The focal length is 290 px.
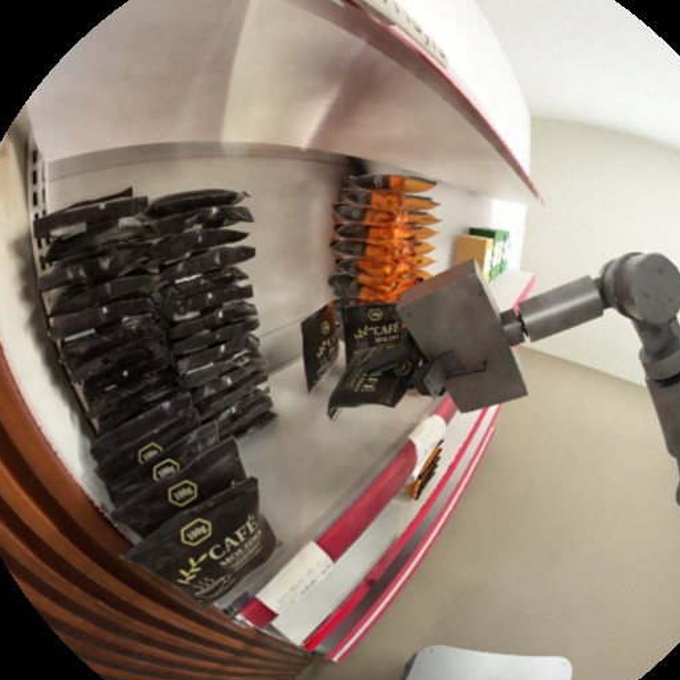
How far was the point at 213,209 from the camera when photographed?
0.252 metres

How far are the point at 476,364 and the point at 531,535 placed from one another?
172.1cm

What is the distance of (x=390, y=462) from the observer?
0.331 m

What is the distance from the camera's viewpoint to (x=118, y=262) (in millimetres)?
204

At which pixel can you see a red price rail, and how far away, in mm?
(339, 536), 253 mm

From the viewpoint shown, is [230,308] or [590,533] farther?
[590,533]

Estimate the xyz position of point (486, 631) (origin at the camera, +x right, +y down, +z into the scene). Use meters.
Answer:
(0.628, 1.362, 0.741)

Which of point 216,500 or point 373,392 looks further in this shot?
point 373,392

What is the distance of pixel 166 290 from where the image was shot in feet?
0.813

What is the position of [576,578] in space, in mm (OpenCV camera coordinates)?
(1237, 1308, 816)

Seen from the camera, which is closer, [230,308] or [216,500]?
[216,500]

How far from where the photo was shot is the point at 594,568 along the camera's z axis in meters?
0.818

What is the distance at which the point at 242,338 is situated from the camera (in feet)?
1.089

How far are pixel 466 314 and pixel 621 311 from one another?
141 millimetres

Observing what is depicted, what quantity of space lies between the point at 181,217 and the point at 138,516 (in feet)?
0.805

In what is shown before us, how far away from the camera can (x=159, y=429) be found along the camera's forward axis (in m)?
0.216

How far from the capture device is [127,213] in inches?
7.57

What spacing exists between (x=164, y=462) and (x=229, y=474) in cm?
5.5

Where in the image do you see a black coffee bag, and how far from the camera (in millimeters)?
(193,539), 147 millimeters
